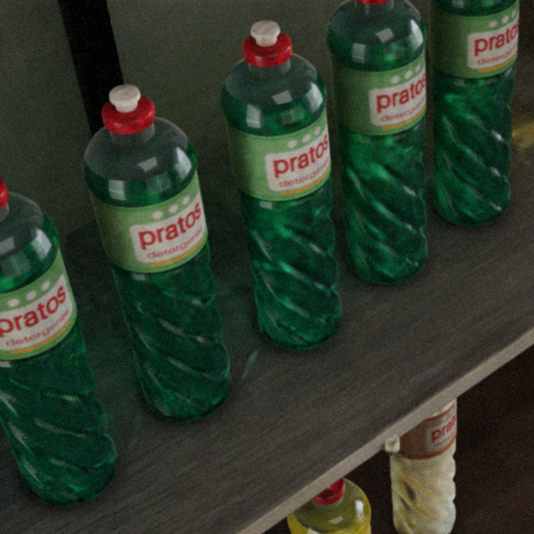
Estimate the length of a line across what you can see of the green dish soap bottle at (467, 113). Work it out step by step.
Real size ≈ 5.7 cm
Endpoints: (432, 113), (511, 113)
Apparent size = 511 − 432 = 79 px
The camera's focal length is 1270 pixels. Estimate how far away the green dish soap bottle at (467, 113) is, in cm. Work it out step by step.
Distance = focal length × real size / apparent size = 1270 × 5.7 / 79 = 91.6 cm
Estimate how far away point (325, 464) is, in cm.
80.1
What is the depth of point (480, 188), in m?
0.935
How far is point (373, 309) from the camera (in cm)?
90.1
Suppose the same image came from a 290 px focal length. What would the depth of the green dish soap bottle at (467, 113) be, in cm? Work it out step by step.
Distance = focal length × real size / apparent size = 290 × 5.7 / 79 = 20.9 cm
